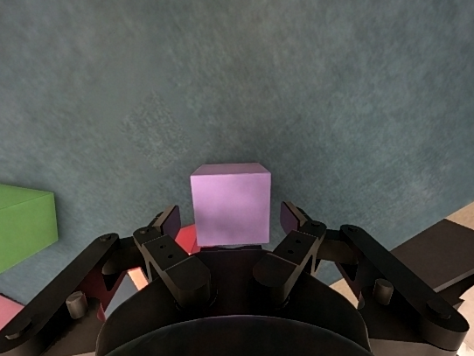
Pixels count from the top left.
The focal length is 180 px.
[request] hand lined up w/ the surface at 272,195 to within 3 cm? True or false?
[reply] false
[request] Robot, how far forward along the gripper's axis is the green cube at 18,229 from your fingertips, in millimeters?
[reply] 32 mm
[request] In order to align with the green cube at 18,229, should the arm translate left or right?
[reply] left
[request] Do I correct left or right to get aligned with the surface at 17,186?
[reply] left
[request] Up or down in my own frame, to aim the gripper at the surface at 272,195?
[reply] down
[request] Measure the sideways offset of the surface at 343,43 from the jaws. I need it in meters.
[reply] 0.118 m right
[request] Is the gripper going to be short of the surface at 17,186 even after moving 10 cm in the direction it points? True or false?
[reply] false
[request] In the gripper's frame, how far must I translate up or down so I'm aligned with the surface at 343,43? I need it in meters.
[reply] 0.154 m up
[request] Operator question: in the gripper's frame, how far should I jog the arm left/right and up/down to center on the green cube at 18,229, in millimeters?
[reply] 229 mm left; 34 mm down
